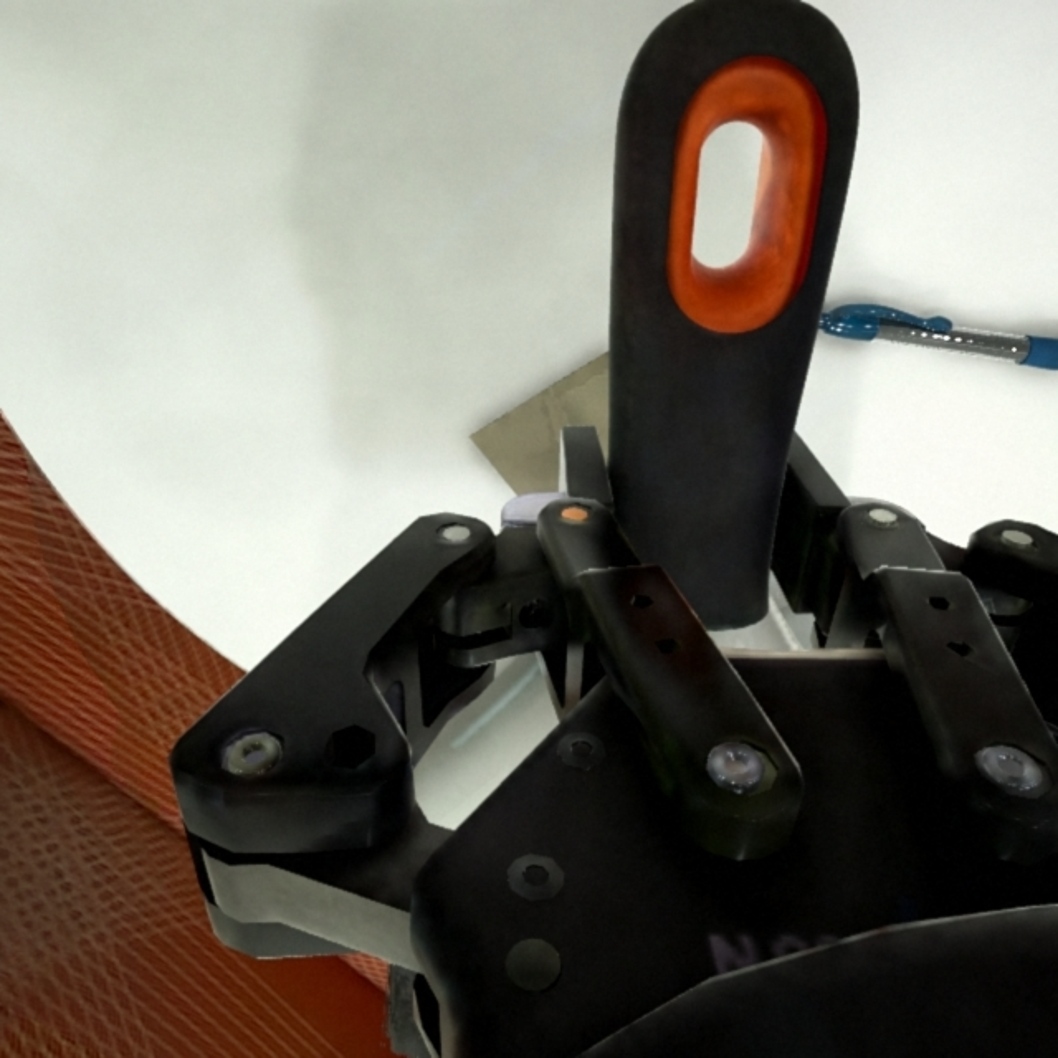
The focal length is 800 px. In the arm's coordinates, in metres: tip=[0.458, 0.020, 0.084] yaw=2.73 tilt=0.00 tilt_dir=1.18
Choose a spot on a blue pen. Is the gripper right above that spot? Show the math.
Blue pen: at (938, 334)
Going straight down, the gripper lands at: (603, 294)
Gap right in the image ~ 0.126 m
Gap up in the image ~ -0.011 m
Image right, in the arm's axes = (cos(yaw), sin(yaw)) = (cos(2.73), sin(2.73)) = (-0.916, 0.400)
Image up, in the arm's axes = (-sin(yaw), cos(yaw)) = (-0.400, -0.916)
Move = gap right * image right + gap up * image up = 0.126 * (-0.916, 0.400) + (-0.011) * (-0.400, -0.916) = (-0.111, 0.060) m
Goal = tip + move = (0.458, 0.020) + (-0.111, 0.060) = (0.347, 0.080) m
Length of the move = sqrt((-0.111)**2 + 0.060**2) = 0.126 m
Lined up (within 0.02 m)? 0.126 >= 0.02, so no
